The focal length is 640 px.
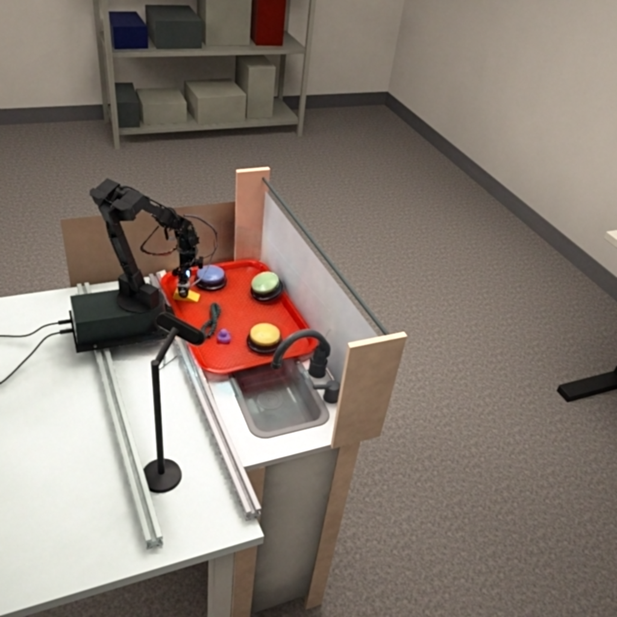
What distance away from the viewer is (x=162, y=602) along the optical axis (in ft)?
5.915

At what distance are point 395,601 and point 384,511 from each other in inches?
11.76

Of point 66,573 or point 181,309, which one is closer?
point 66,573

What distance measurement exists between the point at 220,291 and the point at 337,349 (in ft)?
1.325

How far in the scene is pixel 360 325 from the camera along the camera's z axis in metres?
1.360

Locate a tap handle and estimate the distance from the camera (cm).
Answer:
(328, 396), 144.2 cm

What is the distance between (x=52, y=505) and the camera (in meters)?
1.197

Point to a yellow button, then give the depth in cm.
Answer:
(258, 334), 154.0 cm

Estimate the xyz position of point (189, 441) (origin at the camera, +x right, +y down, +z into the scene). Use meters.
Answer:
(-0.249, 0.279, 1.345)

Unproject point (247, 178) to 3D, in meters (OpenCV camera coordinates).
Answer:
(-0.159, -0.340, 1.674)

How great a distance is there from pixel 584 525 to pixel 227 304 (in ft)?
4.704

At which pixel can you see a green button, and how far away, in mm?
[267, 292], 1682 mm

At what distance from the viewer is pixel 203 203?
11.555ft

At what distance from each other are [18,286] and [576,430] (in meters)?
2.396

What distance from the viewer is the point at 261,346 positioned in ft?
5.023

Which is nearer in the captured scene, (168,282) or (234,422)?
(234,422)

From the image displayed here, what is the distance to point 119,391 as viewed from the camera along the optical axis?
54.89 inches

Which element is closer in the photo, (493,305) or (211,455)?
(211,455)

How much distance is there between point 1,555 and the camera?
1.113m

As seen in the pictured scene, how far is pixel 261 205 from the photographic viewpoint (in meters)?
1.743
